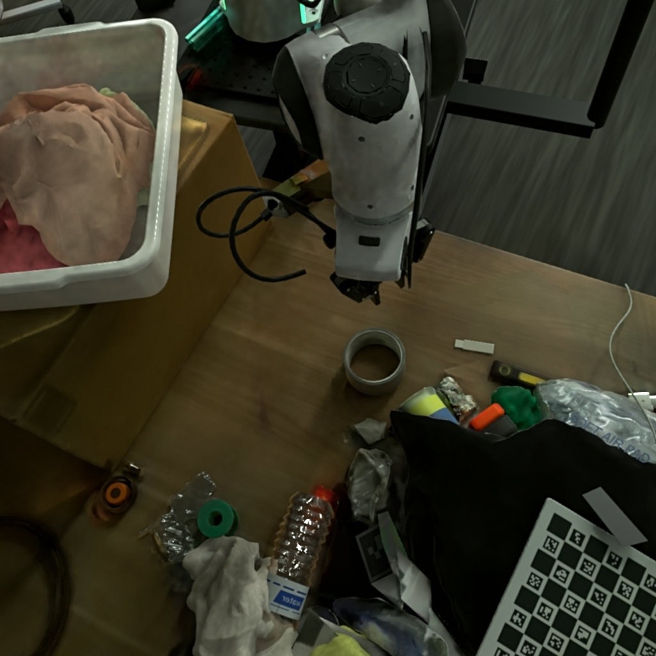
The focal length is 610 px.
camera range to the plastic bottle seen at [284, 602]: 0.72 metres
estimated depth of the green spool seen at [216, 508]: 0.81 metres
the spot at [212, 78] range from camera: 1.06 metres
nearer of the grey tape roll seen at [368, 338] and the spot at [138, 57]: the spot at [138, 57]
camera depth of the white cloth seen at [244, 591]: 0.73 metres
